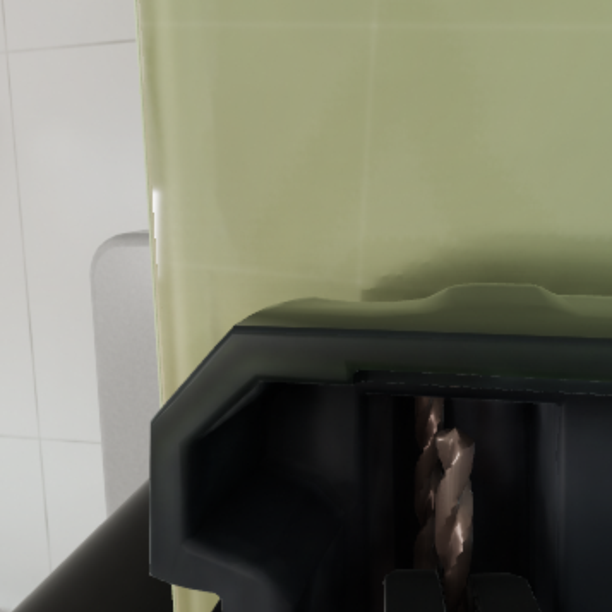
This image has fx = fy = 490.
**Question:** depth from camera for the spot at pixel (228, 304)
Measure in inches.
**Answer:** 4.7 in.

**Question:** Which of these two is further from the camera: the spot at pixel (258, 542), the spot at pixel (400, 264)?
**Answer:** The spot at pixel (400, 264).

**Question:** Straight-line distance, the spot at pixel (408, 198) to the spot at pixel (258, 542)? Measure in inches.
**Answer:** 2.6 in.

